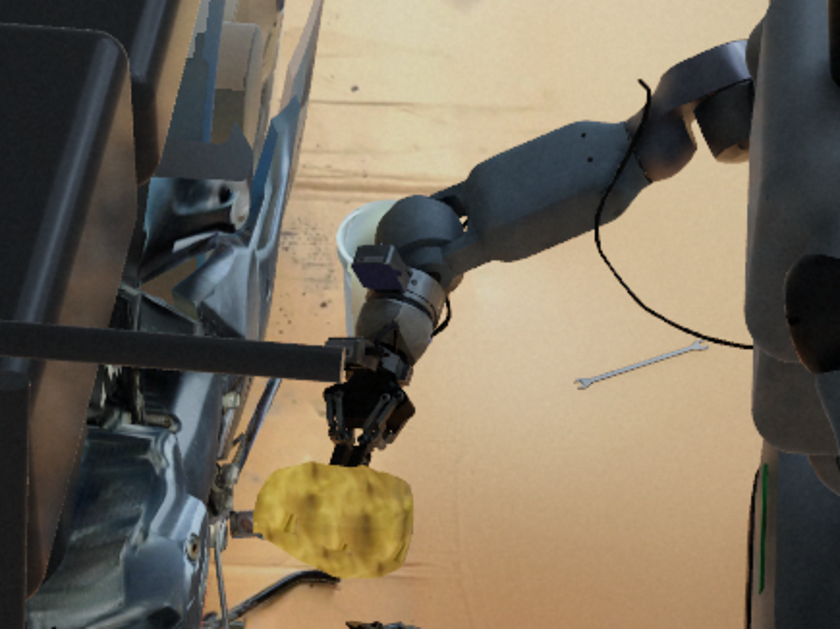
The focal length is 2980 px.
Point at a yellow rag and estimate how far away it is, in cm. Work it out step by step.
Position in the image: (298, 516)
Endpoints: (253, 513), (412, 526)
Span in the image = √((412 − 253)² + (526 − 513)²) = 160 px
True span ≈ 14.6 cm
Distance = focal length × true span ÷ span in the image = 2980 × 14.6 ÷ 160 = 271.9 cm
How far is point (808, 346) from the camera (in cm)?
236.6
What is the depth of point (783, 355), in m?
2.531
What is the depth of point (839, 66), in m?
2.485
